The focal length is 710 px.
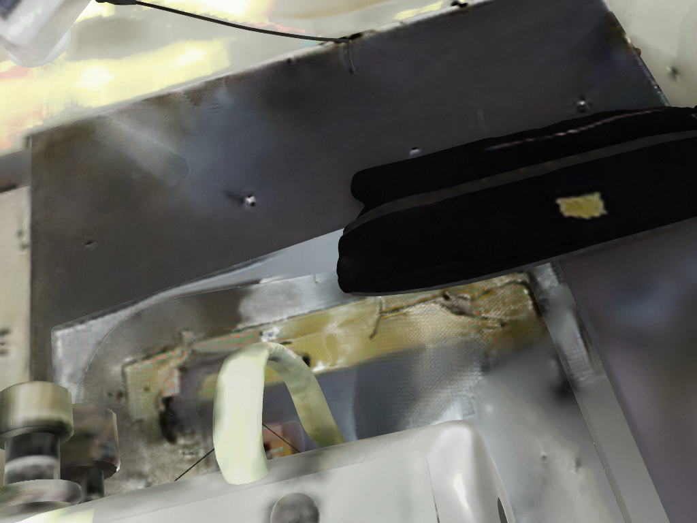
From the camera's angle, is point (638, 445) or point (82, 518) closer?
point (82, 518)

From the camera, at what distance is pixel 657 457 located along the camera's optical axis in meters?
0.395

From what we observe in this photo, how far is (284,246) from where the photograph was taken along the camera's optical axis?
19.59 inches

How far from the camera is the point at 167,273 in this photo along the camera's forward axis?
0.500 m

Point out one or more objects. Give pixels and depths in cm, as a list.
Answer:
- black zippered bag [472, 186]: 45.8 cm

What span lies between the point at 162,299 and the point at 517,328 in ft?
0.776

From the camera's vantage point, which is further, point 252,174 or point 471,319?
point 252,174

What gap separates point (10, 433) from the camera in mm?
175

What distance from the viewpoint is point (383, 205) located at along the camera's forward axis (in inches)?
18.56

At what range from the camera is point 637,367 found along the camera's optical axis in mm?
421

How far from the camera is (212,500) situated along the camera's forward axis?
15.1 centimetres

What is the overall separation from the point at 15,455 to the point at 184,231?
1.152ft

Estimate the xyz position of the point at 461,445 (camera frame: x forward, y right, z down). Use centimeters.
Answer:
(15.2, 2.4, 3.9)

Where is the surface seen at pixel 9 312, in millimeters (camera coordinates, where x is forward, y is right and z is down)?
(497, -236, 35)

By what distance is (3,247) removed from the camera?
52.6 centimetres

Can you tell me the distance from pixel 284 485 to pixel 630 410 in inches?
12.42

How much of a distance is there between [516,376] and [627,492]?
0.085 metres

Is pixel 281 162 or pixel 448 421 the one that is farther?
pixel 281 162
